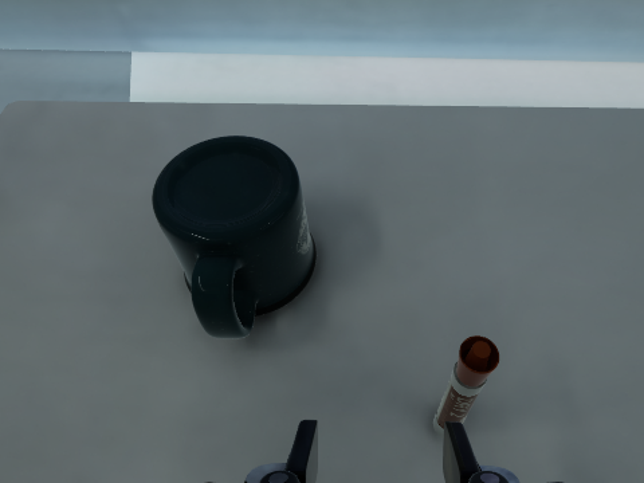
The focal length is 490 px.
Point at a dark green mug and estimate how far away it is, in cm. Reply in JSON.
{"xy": [255, 244], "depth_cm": 30.8}
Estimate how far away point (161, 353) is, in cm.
35.2
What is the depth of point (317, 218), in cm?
42.6
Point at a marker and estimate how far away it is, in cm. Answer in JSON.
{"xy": [459, 405], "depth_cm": 26.8}
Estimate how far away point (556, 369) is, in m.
0.348
